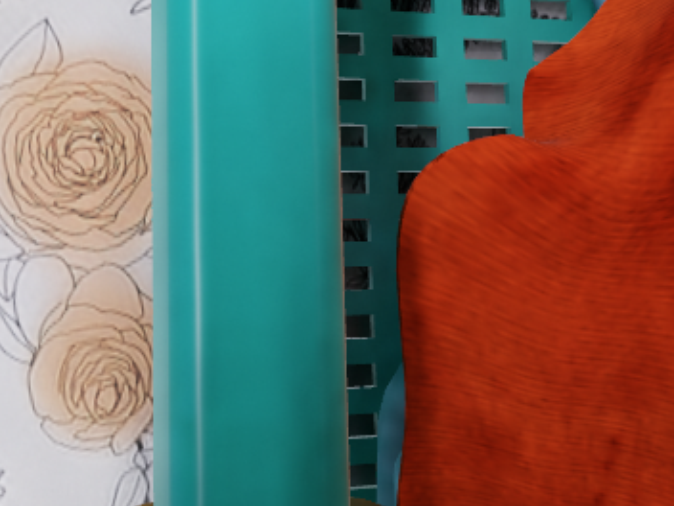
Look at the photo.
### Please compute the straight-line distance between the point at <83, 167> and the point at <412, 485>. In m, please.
0.083 m

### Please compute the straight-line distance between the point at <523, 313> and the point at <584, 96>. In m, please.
0.032 m

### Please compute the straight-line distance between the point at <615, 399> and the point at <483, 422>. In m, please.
0.018 m

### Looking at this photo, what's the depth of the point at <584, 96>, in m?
0.124 m

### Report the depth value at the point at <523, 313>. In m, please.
0.123 m

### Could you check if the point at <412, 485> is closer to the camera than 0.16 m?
yes

